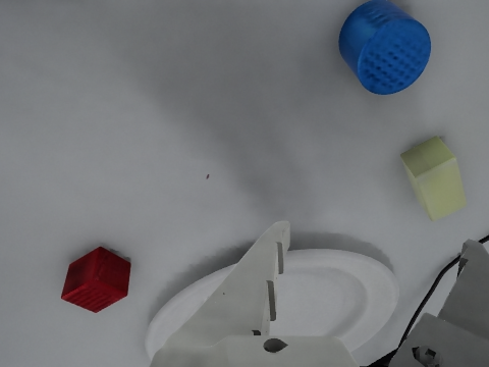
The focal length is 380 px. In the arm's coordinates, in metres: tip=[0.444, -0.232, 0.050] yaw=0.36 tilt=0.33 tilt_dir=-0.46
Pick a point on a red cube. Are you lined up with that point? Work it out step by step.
Red cube: at (91, 285)
Going straight down, the gripper lands at: (300, 159)
Gap right in the picture ≈ -0.101 m
Gap up in the picture ≈ -0.039 m
Picture right, in the arm's axes = (cos(yaw), sin(yaw)) = (cos(0.36), sin(0.36)) = (0.936, 0.352)
Picture up, in the arm's axes = (-sin(yaw), cos(yaw)) = (-0.352, 0.936)
Move = gap right × picture right + gap up × picture up = -0.101 × (0.936, 0.352) + (-0.039) × (-0.352, 0.936) = (-0.081, -0.072) m
Target = tip + move = (0.444, -0.232) + (-0.081, -0.072) = (0.363, -0.304) m
Distance to move = √((-0.081)² + (-0.072)²) = 0.108 m
Lined up (within 0.02 m)? 0.108 ≥ 0.02, so no
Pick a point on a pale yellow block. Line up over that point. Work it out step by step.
Pale yellow block: at (427, 175)
Going straight down, the gripper lands at: (300, 159)
Gap right in the picture ≈ 0.057 m
Gap up in the picture ≈ -0.005 m
Picture right, in the arm's axes = (cos(yaw), sin(yaw)) = (cos(0.36), sin(0.36)) = (0.936, 0.352)
Picture up, in the arm's axes = (-sin(yaw), cos(yaw)) = (-0.352, 0.936)
Move = gap right × picture right + gap up × picture up = 0.057 × (0.936, 0.352) + (-0.005) × (-0.352, 0.936) = (0.055, 0.015) m
Target = tip + move = (0.444, -0.232) + (0.055, 0.015) = (0.499, -0.217) m
Distance to move = √(0.055² + 0.015²) = 0.057 m
Lined up already (within 0.02 m)? 0.057 ≥ 0.02, so no
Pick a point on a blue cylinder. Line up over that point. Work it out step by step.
Blue cylinder: at (388, 49)
Going straight down, the gripper lands at: (300, 159)
Gap right in the picture ≈ 0.025 m
Gap up in the picture ≈ 0.059 m
Picture right, in the arm's axes = (cos(yaw), sin(yaw)) = (cos(0.36), sin(0.36)) = (0.936, 0.352)
Picture up, in the arm's axes = (-sin(yaw), cos(yaw)) = (-0.352, 0.936)
Move = gap right × picture right + gap up × picture up = 0.025 × (0.936, 0.352) + 0.059 × (-0.352, 0.936) = (0.003, 0.064) m
Target = tip + move = (0.444, -0.232) + (0.003, 0.064) = (0.447, -0.168) m
Distance to move = √(0.003² + 0.064²) = 0.064 m
Lined up already (within 0.02 m)? 0.064 ≥ 0.02, so no
